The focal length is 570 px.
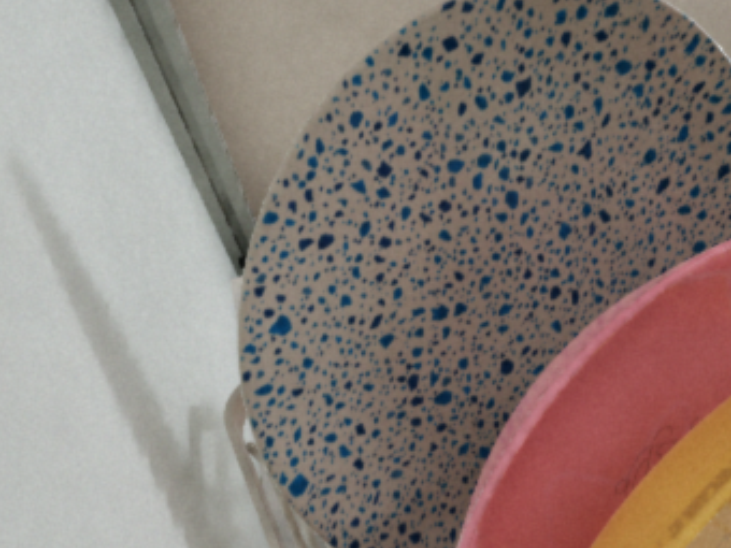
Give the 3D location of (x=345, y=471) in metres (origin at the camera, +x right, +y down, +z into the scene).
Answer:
(-0.008, 0.074, 0.211)

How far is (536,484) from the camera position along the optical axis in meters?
0.176

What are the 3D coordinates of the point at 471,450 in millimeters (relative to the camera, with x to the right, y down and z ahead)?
(45, 74, 235)

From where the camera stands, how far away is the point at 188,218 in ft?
1.206

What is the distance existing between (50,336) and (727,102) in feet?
0.838

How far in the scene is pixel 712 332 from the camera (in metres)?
0.184

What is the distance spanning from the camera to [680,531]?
0.106m

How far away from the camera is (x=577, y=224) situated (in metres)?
0.226

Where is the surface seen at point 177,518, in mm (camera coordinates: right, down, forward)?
(-63, 82, 191)

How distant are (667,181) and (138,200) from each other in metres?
0.234

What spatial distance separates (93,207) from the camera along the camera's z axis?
0.673 ft

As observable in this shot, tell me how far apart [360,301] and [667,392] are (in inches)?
4.23

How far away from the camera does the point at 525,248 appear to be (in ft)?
0.722

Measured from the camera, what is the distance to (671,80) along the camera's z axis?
8.61 inches

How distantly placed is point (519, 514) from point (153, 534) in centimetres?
11.2

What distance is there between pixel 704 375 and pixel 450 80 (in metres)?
0.132

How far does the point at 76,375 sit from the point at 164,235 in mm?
150

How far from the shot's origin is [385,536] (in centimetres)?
22.2

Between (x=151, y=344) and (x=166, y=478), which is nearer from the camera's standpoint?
(x=166, y=478)
